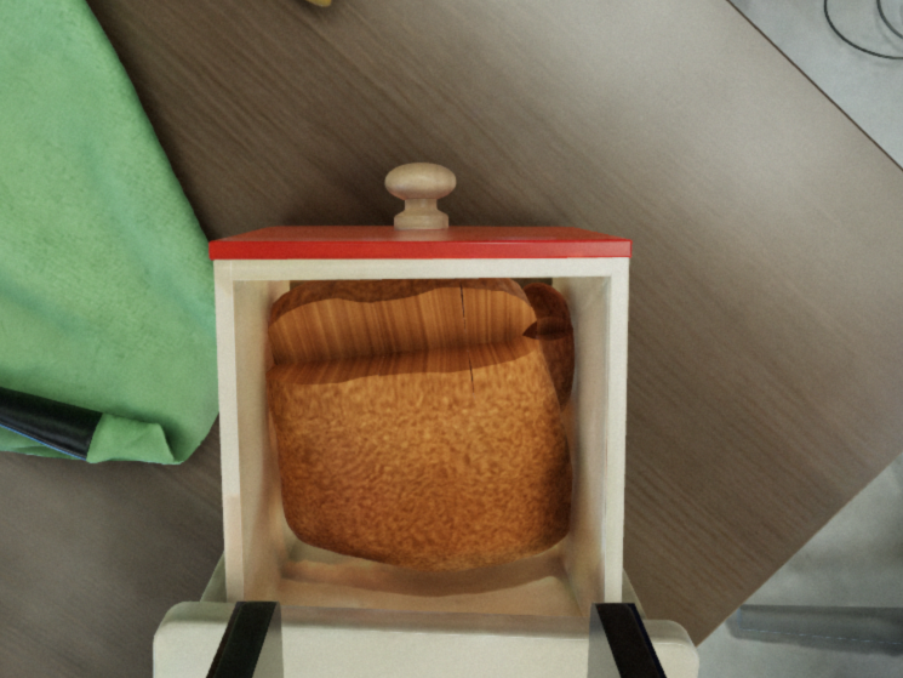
Question: How far should the end effector advance along its axis to be level with pixel (839, 476)? Tell me briefly.
Answer: Roughly 16 cm ahead of the tips.

Question: How far should the end effector advance along its axis to be level with pixel (335, 92)? Tell me briefly.
Answer: Roughly 16 cm ahead of the tips.

Question: Give the lateral move that would center the gripper on pixel (335, 92). Tell me briefly.
Answer: Maybe 4 cm to the left.

Question: Relative to the gripper, how far over to the left or right is pixel (839, 476)? Tell me briefly.
Answer: About 17 cm to the right.

